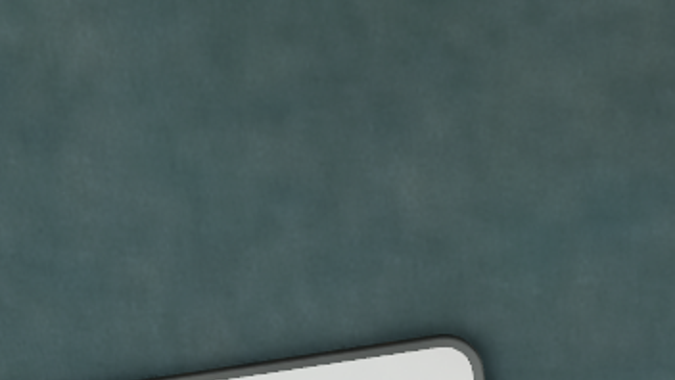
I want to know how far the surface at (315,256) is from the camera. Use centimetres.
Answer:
46.4 cm.
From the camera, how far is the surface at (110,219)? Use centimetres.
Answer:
47.1 cm.
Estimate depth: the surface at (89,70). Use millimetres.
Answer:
462 mm.
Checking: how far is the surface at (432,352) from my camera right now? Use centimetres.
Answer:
45.9 cm.
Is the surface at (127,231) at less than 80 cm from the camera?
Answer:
Yes.
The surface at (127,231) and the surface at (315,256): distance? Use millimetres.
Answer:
76 mm.
